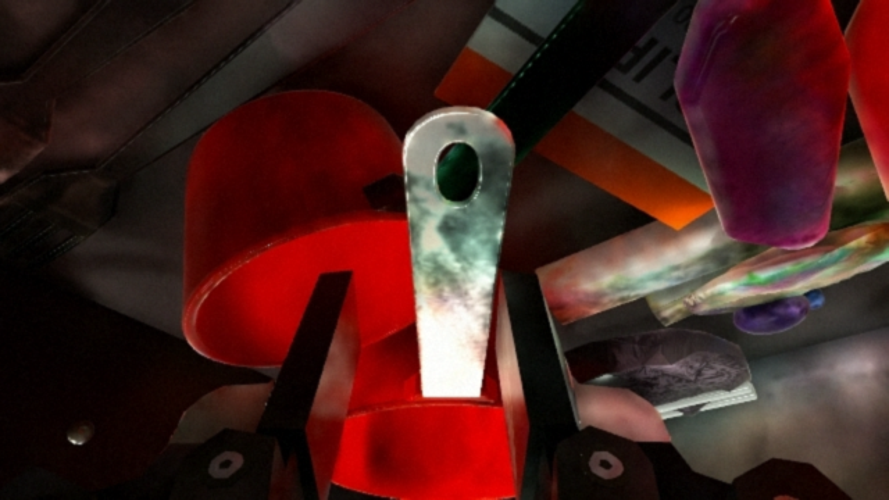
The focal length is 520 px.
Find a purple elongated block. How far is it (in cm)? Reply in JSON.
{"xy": [766, 167], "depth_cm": 8.8}
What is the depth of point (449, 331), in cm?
10.6
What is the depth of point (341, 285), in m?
0.094
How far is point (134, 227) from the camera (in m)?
0.155
